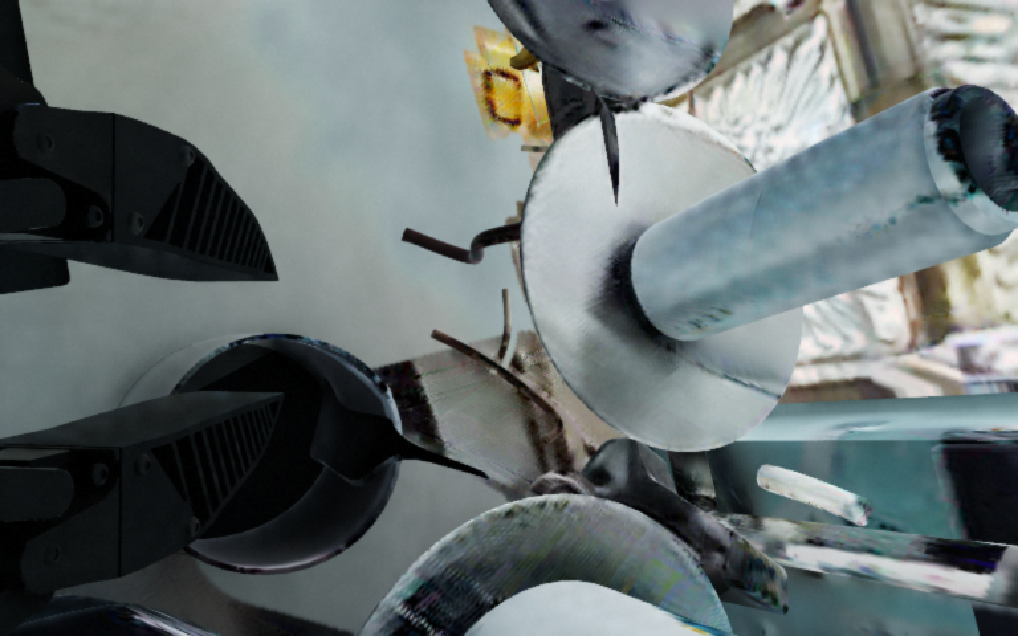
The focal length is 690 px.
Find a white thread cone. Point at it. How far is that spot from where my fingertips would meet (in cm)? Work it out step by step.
Where the fingertips would meet: pixel (232, 336), depth ~ 17.9 cm
White thread cone: pixel (842, 233), depth ~ 15.9 cm
Ahead = object depth - fingertip depth = 15.9 - 17.9 = -2.0 cm
Right of the fingertips ~ 14.8 cm
Down from the fingertips ~ -2.4 cm
Straight-line distance = sqrt(ahead**2 + right**2 + down**2) = sqrt((-2.0)**2 + 14.8**2 + (-2.4)**2) = 15.1 cm
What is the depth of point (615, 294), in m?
0.231
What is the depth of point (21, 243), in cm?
12.0
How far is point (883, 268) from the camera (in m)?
0.161
